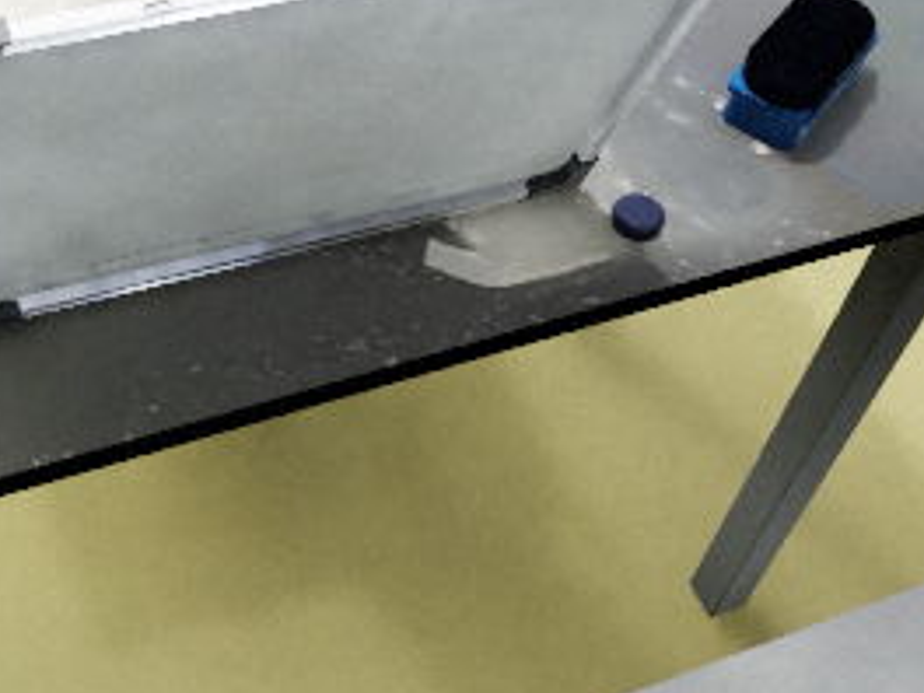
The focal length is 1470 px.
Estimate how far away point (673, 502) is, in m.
1.663
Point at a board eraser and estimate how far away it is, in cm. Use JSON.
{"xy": [778, 89], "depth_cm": 94.2}
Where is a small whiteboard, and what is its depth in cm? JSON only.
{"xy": [166, 152], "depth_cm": 73.2}
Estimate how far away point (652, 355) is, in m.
1.794
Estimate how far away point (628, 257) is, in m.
0.908
